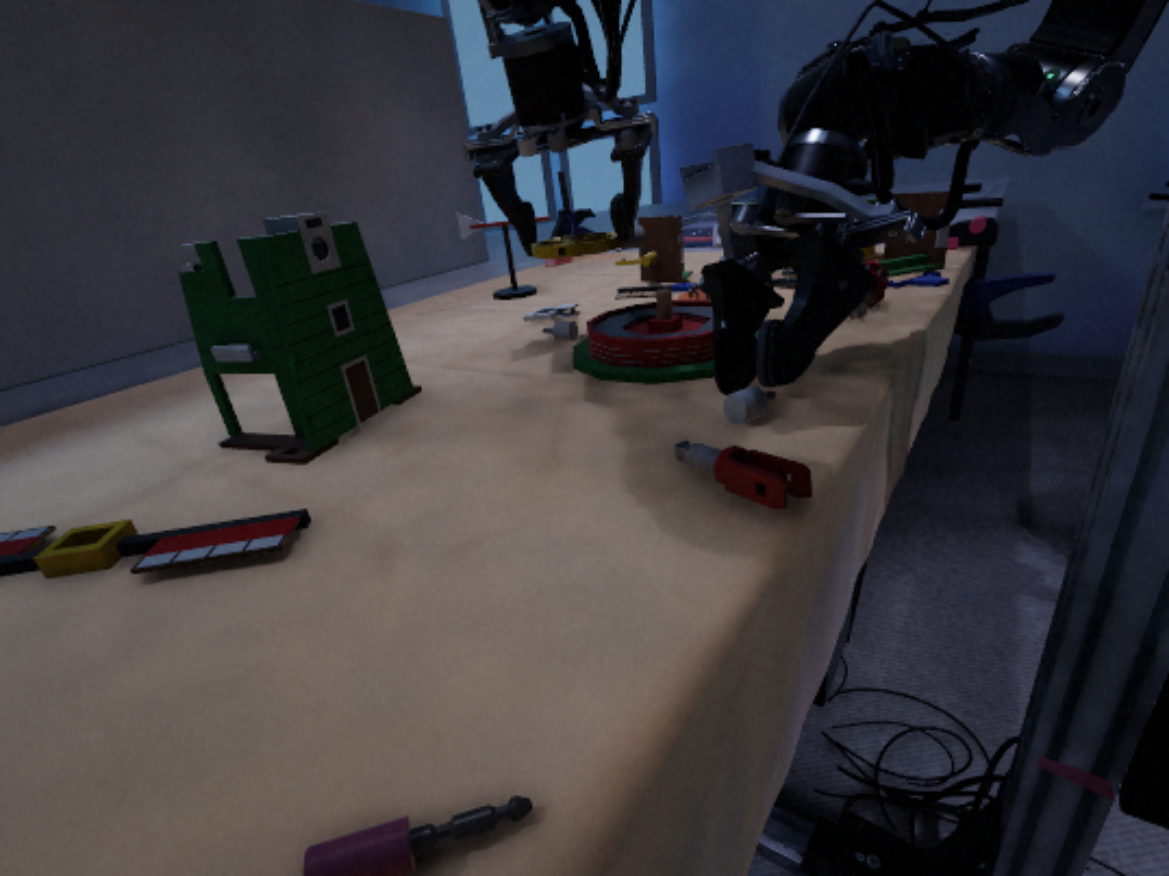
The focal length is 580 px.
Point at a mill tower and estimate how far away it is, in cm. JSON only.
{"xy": [355, 374], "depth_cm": 42.7}
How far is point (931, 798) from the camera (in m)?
0.774
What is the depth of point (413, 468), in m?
0.364
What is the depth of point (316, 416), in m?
0.394
